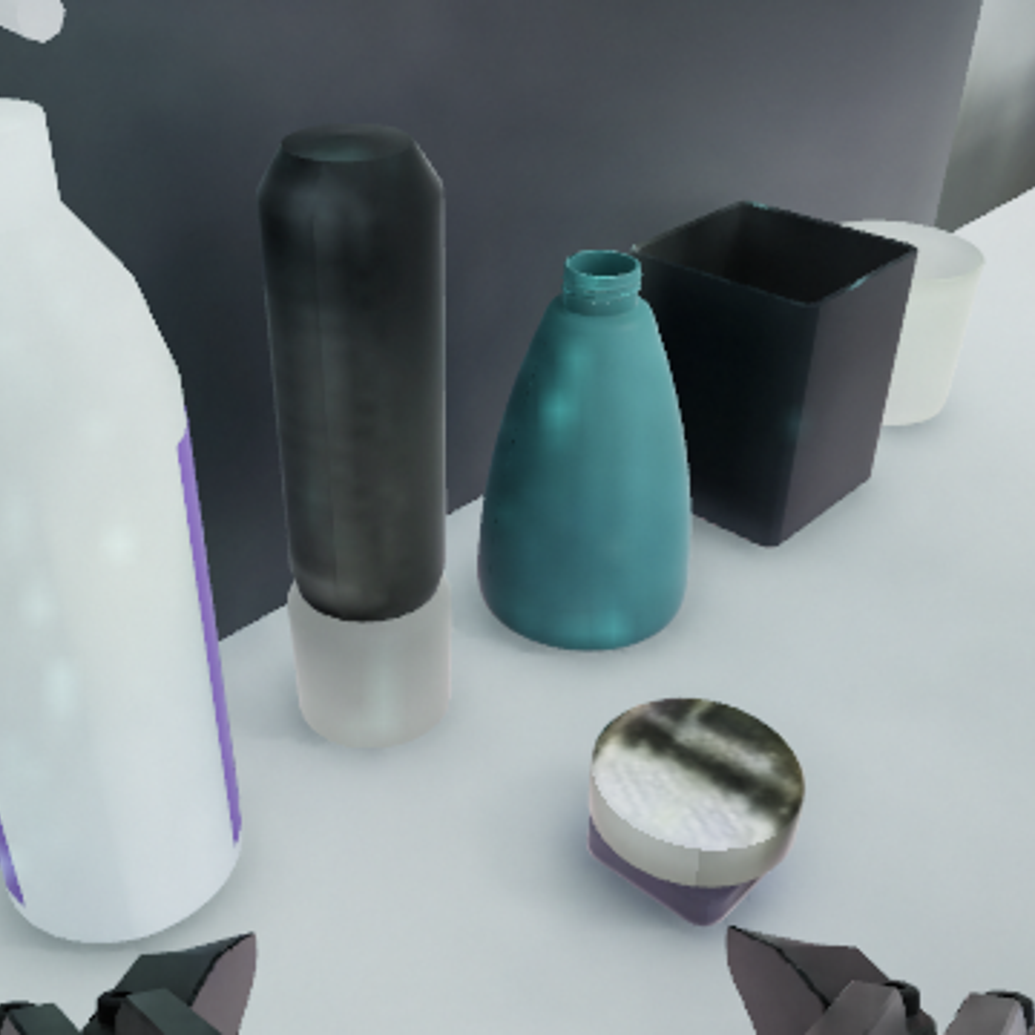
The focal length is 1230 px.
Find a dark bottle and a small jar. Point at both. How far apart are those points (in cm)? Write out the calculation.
Dark bottle: pixel (386, 668), depth ≈ 40.0 cm
Small jar: pixel (697, 789), depth ≈ 35.3 cm
Difference in the image plane ≈ 9.5 cm
Depth difference = 40.0 - 35.3 = 4.7 cm
Total distance = √(difference in the image plane² + depth difference²) = √(9.5² + 4.7²) = 10.6 cm
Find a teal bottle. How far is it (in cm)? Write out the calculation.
Pixel: (564, 524)
Edges: (583, 253), (583, 652)
Apparent span = 652 - 253 = 399 px
True span ≈ 14.4 cm
Distance = focal length × true span / apparent span = 1230 × 14.4 / 399 = 44.4 cm
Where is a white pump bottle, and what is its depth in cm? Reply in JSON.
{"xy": [79, 587], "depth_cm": 28.4}
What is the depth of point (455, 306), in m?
0.465
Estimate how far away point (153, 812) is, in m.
0.329
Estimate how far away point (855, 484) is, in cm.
55.1
